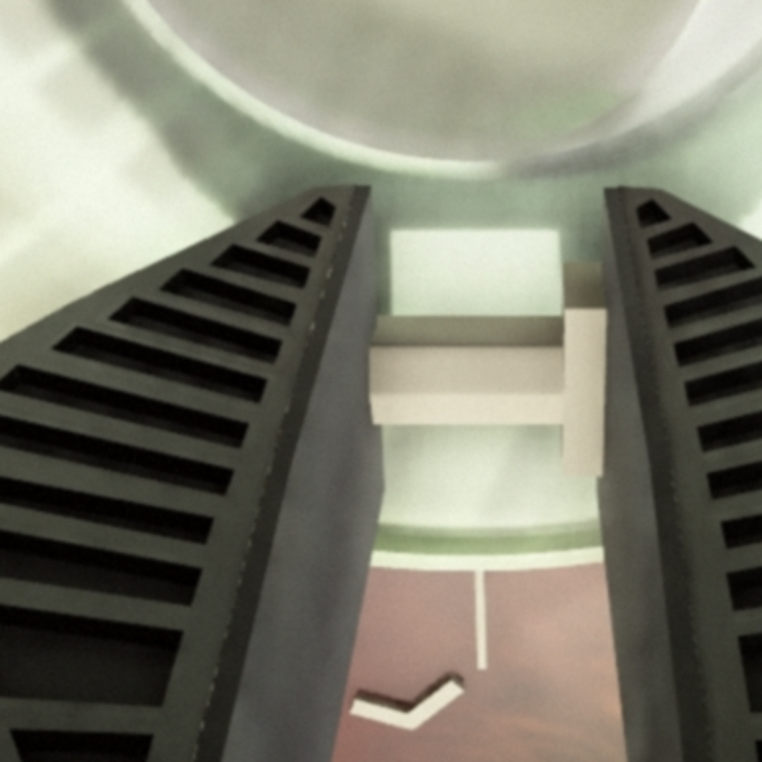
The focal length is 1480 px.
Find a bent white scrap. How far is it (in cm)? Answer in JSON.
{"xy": [413, 713], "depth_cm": 26.0}
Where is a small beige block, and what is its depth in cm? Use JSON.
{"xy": [508, 389], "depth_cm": 11.1}
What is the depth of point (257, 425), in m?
0.080
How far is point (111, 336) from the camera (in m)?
0.090
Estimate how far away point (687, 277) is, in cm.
10.0
